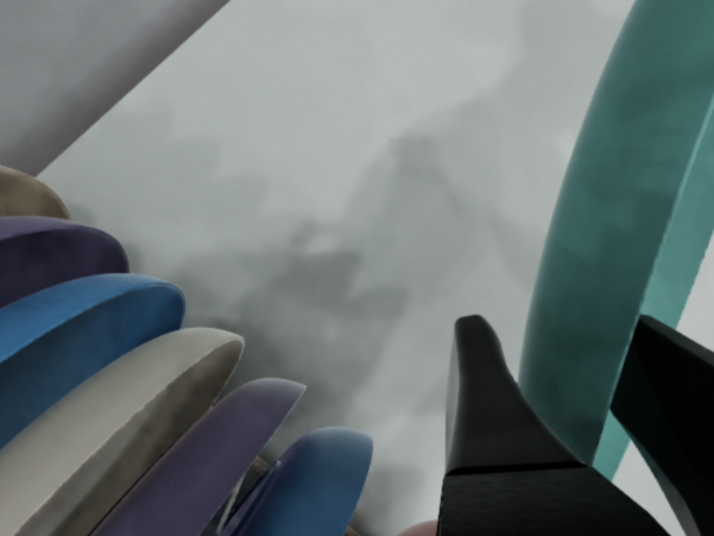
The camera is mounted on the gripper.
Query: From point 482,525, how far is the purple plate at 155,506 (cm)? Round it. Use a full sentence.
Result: Point 482,525 and the purple plate at 155,506 sit about 13cm from each other.
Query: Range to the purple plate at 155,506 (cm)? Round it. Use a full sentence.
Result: The distance between the lens and the purple plate at 155,506 is 15cm.
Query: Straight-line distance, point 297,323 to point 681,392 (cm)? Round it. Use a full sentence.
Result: The 3D distance between point 297,323 and point 681,392 comes to 26cm.
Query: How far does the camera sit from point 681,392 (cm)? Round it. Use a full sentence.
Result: Point 681,392 appears at a camera distance of 9cm.
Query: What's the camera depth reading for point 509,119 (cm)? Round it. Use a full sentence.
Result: Point 509,119 has a depth from the camera of 37cm.
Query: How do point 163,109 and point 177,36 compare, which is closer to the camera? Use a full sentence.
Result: The nearer to the camera, of point 163,109 and point 177,36, is point 163,109.
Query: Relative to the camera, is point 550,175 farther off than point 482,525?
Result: Yes.
